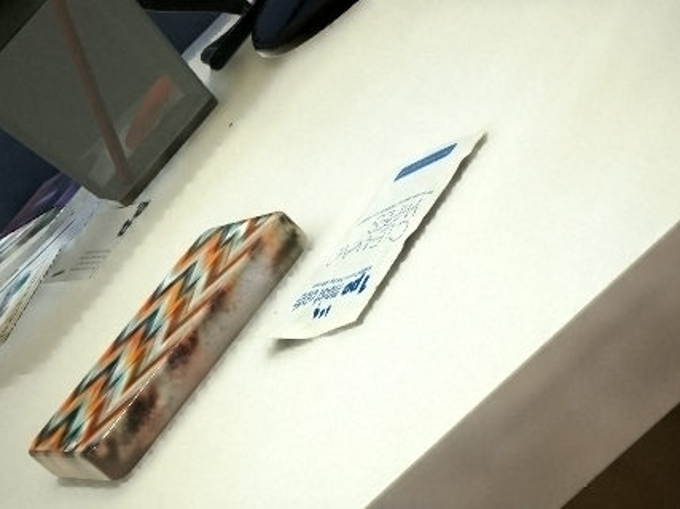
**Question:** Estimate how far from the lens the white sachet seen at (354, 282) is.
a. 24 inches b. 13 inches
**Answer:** a.

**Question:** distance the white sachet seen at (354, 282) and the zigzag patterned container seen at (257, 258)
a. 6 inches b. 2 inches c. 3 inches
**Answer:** c.

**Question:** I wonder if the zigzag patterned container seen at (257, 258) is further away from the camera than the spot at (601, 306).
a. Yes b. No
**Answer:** a.

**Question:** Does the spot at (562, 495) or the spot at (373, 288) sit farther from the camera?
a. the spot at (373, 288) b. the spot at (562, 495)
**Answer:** a.

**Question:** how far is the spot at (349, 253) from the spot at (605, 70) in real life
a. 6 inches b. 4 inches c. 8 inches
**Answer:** b.

